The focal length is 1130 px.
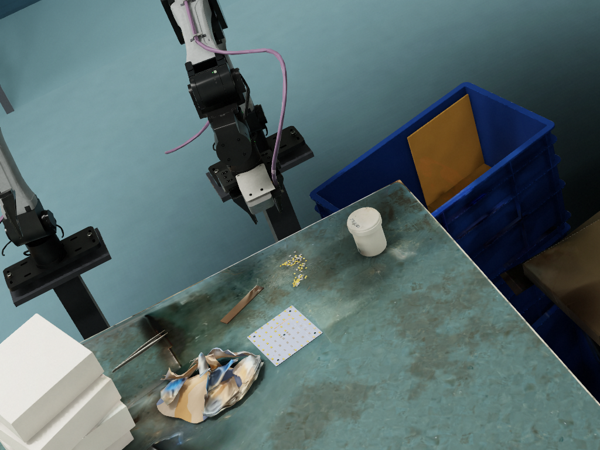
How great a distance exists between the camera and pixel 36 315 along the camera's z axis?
189.3 cm

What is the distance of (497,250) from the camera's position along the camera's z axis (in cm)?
256.4

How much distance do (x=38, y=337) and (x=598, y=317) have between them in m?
1.062

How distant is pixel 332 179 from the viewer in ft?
8.407

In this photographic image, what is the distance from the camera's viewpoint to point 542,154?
2515 mm

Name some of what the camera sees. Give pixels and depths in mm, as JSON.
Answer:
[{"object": "white box", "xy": [51, 372], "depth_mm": 1780}, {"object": "blue crate", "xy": [511, 215], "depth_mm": 2539}, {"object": "white led circuit board", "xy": [270, 333], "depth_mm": 1995}]

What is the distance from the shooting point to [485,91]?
2.638 meters

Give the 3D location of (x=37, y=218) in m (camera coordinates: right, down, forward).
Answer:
(-0.496, -0.012, 2.145)

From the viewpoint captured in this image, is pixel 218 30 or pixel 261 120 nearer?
pixel 218 30

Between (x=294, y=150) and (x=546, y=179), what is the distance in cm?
61.3

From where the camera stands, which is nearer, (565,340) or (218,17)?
(218,17)

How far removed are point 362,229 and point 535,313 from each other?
2.995 feet

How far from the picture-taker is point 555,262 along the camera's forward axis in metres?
2.334

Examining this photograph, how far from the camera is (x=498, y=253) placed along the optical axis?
257.0cm

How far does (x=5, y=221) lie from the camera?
7.024 ft

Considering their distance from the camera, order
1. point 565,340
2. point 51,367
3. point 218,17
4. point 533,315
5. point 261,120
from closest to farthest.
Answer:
point 51,367 < point 218,17 < point 261,120 < point 565,340 < point 533,315

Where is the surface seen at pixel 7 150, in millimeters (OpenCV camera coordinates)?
(-547, -139, 2125)

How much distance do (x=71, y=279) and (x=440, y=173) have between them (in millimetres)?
950
